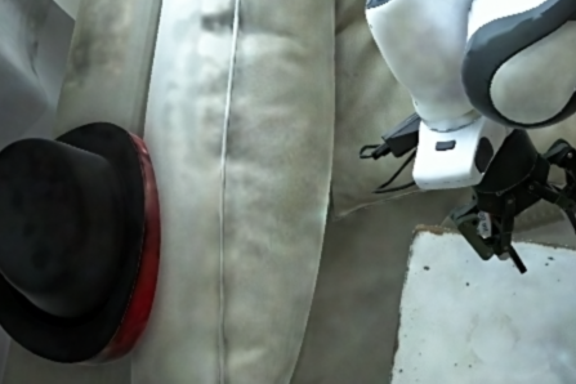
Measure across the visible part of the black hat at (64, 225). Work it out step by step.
Real size ~ 25.6 cm
Endpoints: (64, 133), (64, 363)
Apparent size = 363 - 133 = 230 px
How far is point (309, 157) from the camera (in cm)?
104.2
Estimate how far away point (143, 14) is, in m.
1.053
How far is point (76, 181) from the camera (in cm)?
87.0
